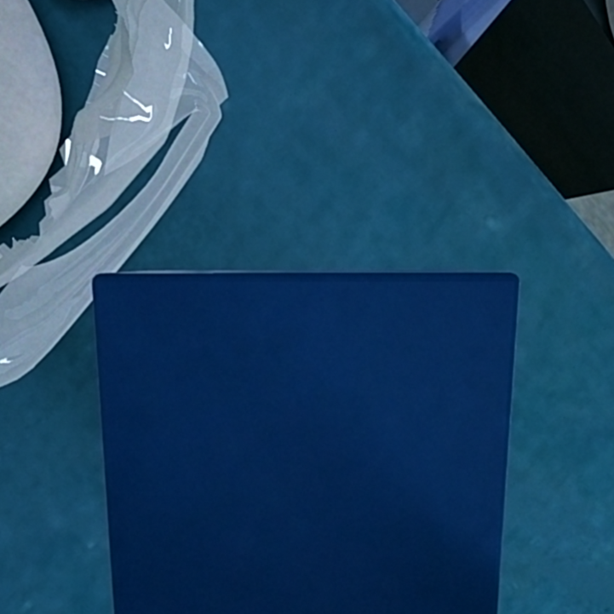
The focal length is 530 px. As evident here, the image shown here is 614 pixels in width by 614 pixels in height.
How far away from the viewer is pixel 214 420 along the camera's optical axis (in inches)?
2.54

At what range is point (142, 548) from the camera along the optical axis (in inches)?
2.57

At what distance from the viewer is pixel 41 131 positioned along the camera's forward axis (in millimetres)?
275

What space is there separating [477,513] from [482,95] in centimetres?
45.1

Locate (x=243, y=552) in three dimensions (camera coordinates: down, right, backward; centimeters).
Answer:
(3.2, -0.8, -6.6)

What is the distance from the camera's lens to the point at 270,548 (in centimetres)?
6.6

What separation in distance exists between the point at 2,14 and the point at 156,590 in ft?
0.978

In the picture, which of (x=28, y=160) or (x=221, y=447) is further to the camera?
(x=28, y=160)

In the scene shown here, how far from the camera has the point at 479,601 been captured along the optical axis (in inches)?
2.66

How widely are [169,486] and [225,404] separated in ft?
0.042

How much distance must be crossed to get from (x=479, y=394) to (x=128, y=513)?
46mm

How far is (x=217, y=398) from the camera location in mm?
64

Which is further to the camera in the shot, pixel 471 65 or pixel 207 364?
pixel 471 65

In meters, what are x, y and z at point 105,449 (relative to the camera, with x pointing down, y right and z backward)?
(0.018, -0.025, -0.064)

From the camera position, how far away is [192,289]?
6.3 cm

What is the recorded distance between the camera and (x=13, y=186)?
271 mm

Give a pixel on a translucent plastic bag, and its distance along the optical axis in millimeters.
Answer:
(157, 8), 249 millimeters

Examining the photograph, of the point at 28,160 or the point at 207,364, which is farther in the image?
the point at 28,160
